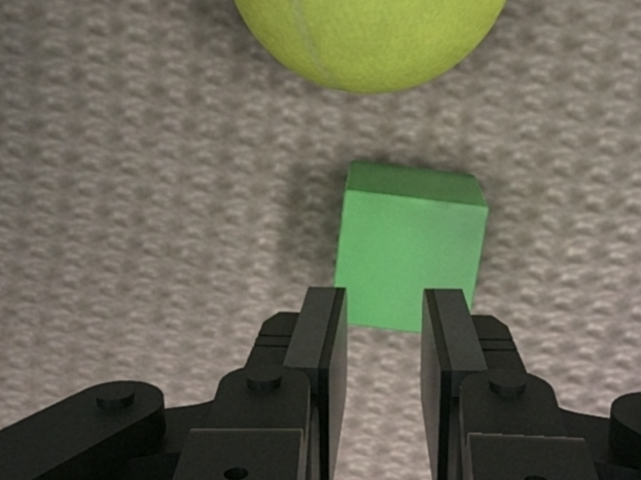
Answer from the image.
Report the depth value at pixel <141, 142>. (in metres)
Approx. 0.253m.
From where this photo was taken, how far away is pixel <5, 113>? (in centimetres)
Approx. 25.3cm.
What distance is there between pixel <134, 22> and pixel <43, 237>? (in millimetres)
Approx. 71mm.
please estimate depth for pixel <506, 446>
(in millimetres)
Approx. 89mm.
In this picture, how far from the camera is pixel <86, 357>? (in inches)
Approx. 10.8in.
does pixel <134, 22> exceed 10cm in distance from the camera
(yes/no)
Yes.
